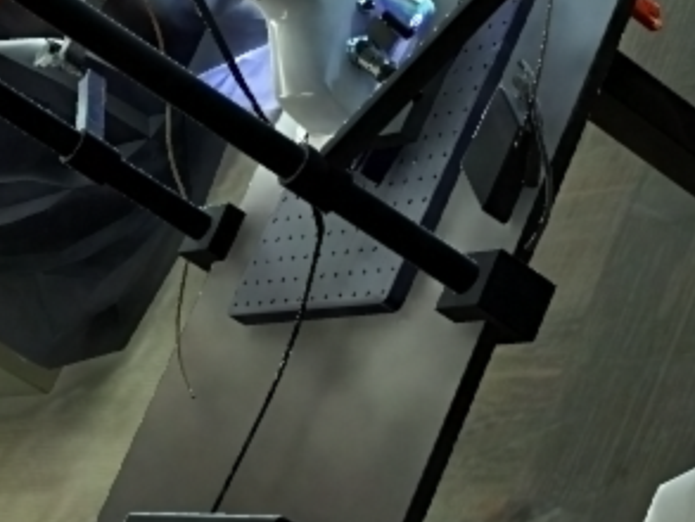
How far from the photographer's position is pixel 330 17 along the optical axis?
265.3 centimetres

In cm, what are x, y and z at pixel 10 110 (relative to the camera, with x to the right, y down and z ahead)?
(-35.4, -15.8, 281.5)

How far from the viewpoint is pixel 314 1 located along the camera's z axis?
265.4 centimetres

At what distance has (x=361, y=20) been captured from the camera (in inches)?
104.87

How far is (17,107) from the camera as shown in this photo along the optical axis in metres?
2.82

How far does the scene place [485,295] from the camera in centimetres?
238.2

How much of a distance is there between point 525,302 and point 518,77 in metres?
0.26

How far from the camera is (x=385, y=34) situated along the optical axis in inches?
104.55

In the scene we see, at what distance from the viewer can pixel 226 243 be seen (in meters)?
2.92

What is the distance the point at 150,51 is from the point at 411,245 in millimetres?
302

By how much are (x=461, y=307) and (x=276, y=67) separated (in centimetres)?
42.4

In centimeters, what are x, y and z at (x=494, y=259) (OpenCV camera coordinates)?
(13.2, -0.1, 239.4)

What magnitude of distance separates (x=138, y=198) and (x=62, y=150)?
101 millimetres

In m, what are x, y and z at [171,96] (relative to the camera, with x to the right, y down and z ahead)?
(-0.148, -0.139, 2.258)

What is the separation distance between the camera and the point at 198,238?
2.93m

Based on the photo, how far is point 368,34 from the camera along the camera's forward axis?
8.714 feet
